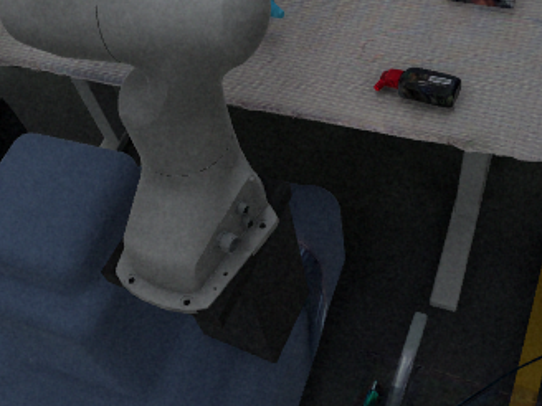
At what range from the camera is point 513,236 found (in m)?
1.568

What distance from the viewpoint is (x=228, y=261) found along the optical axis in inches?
31.17

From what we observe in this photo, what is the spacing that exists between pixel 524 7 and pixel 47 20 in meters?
0.735

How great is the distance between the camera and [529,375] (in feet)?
4.552

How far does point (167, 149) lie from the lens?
66.8 cm

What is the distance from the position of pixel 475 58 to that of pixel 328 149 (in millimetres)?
857

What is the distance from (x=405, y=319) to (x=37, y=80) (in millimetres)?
1414

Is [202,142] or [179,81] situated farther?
[202,142]

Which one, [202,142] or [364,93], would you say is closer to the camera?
[202,142]

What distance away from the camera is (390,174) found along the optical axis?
171.8 centimetres

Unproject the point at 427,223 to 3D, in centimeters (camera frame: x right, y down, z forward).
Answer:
(38.5, 5.1, 162.2)

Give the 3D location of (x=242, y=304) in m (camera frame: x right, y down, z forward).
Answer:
(-0.041, 0.142, 0.911)

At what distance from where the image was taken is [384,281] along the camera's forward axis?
155.4cm

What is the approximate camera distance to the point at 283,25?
1.049 meters

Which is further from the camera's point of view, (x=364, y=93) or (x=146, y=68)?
(x=364, y=93)

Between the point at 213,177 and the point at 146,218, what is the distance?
0.096 m

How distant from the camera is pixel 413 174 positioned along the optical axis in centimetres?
170.7
